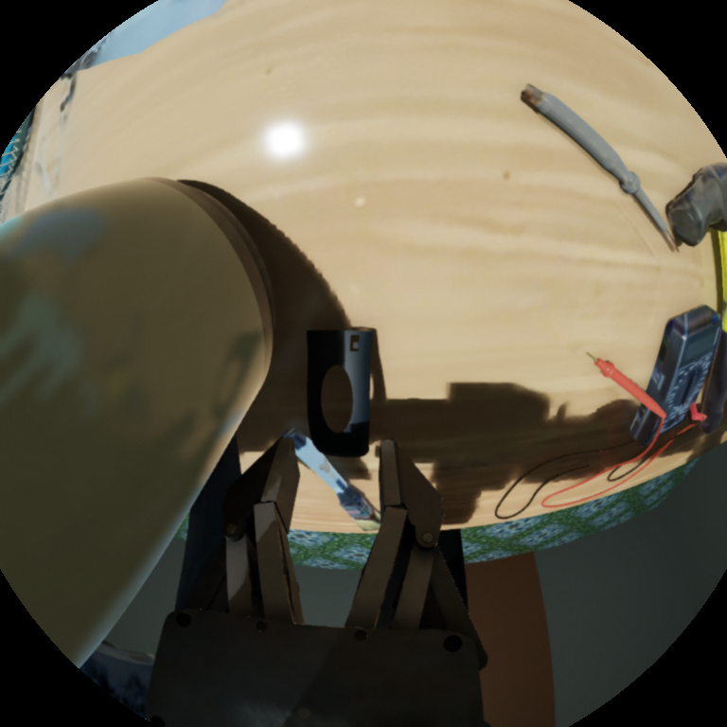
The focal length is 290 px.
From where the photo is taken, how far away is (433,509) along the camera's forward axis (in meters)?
0.095

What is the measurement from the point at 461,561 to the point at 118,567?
0.499 m

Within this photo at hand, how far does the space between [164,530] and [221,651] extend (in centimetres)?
3.9

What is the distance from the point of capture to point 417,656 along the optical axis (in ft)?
0.134

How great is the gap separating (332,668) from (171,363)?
8.6cm

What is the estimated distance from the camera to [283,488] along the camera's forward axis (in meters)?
0.109

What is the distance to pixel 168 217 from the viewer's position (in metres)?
0.071

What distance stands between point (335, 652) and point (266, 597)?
0.031 meters

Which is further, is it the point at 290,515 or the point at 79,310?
the point at 290,515

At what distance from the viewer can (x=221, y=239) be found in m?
0.092

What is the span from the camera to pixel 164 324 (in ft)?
0.206

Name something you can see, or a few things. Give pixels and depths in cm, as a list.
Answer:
- multimeter [689, 351]: 10.7 cm
- grey screwdriver [534, 95]: 6.7 cm
- paint brush [316, 463]: 20.3 cm

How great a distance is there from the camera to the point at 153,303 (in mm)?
60

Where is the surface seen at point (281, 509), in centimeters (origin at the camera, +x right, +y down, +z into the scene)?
(-3.3, 6.0, 10.4)

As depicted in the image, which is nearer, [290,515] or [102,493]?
[102,493]

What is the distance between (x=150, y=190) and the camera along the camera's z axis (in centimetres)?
7.2

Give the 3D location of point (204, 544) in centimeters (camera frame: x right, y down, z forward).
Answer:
(-7.7, 8.8, 10.6)

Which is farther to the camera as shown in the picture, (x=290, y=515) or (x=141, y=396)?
(x=290, y=515)
